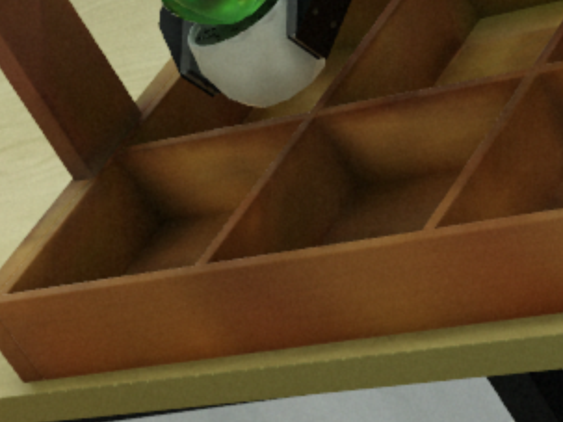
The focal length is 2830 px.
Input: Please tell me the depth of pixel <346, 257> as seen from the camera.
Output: 120 cm
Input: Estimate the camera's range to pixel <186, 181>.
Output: 140 cm
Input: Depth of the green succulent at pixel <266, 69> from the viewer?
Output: 138 cm
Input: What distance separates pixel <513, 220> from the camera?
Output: 114 cm
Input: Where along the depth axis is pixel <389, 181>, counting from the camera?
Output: 133 cm
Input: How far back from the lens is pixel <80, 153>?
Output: 140 cm
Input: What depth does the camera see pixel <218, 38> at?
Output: 139 cm
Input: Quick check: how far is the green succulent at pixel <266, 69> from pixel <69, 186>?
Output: 12 cm
